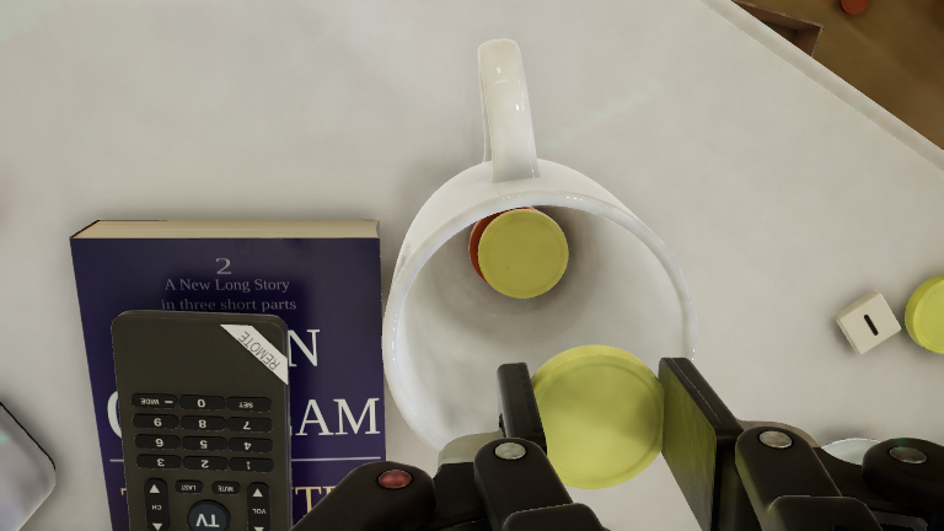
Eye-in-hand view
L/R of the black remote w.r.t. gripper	left
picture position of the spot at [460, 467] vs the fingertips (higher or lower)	lower
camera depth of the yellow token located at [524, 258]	275 mm
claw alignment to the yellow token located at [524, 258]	left 5 mm, up 3 mm
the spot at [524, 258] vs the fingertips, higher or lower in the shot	higher
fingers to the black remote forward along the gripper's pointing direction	73 mm
